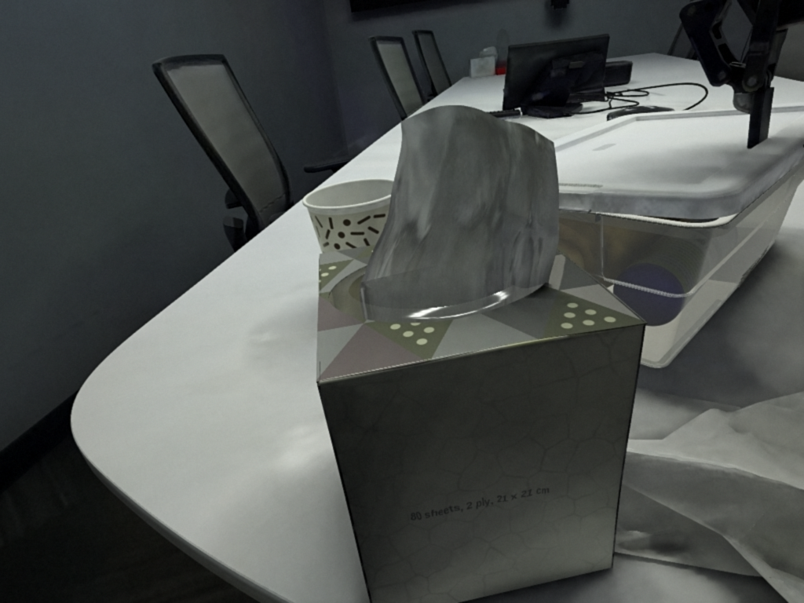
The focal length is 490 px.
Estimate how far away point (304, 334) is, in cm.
44.3
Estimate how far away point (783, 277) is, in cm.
43.0
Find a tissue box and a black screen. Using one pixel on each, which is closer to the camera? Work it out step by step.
Tissue box: at (434, 479), depth: about 17.8 cm
Black screen: at (549, 92), depth: about 133.5 cm
Compare the depths: 17.8 < 133.5
Closer: tissue box
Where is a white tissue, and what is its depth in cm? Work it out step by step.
Location: (487, 208)
Opposite edges: (391, 198), (558, 240)
Span in the image = sqrt((558 - 391)^2 + (240 - 198)^2) = 172 px
True span: about 6.4 cm
Distance = focal length * true span / span in the image = 490 * 6.4 / 172 = 18.2 cm
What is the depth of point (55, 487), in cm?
132.5
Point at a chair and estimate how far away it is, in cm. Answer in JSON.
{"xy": [221, 93], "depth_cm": 140.6}
